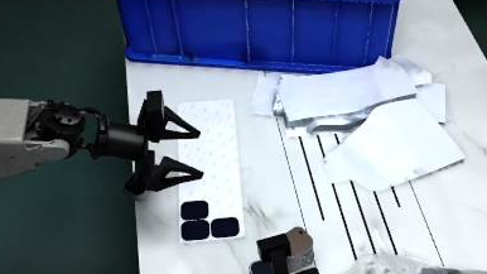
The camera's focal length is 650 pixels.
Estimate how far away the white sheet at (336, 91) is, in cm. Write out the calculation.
True size ≈ 28.4 cm
Opposite edges: (282, 106), (407, 73)
Size in pixels = sqrt((407 - 282)^2 + (106 - 73)^2) = 129 px
Distance from the camera = focal length * true size / size in pixels = 650 * 28.4 / 129 = 143.1 cm
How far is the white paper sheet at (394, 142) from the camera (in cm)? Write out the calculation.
True size ≈ 24.2 cm
Opposite edges: (326, 168), (440, 125)
Size in pixels = sqrt((440 - 326)^2 + (168 - 125)^2) = 122 px
Distance from the camera = focal length * true size / size in pixels = 650 * 24.2 / 122 = 128.9 cm
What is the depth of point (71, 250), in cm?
200.4
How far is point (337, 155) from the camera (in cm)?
127.7
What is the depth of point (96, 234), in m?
2.04
